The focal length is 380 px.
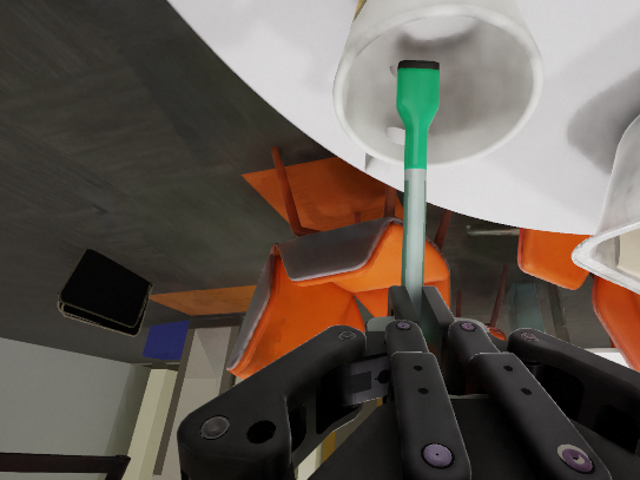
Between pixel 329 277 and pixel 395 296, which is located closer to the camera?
pixel 395 296

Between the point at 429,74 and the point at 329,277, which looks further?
the point at 329,277

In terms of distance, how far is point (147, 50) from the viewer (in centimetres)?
117.5

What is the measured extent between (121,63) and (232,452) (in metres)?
1.411

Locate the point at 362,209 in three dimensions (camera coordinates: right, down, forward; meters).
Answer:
(0.214, -0.149, 1.845)

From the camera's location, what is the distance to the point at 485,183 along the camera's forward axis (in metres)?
0.362

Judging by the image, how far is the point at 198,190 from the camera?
6.024ft

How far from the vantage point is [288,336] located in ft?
4.468

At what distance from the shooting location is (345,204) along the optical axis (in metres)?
1.821

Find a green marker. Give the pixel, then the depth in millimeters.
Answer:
(414, 211), 161 millimeters

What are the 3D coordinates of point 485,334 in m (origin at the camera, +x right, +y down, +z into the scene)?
(0.053, 0.030, 0.116)

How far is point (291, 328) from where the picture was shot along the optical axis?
1371 mm

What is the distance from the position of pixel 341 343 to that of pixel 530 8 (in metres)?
0.226

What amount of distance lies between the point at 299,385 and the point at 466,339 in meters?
0.053

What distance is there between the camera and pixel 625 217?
9.14 inches

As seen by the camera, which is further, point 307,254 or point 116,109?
point 116,109

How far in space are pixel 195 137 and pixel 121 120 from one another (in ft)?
0.808

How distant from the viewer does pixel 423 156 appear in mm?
161
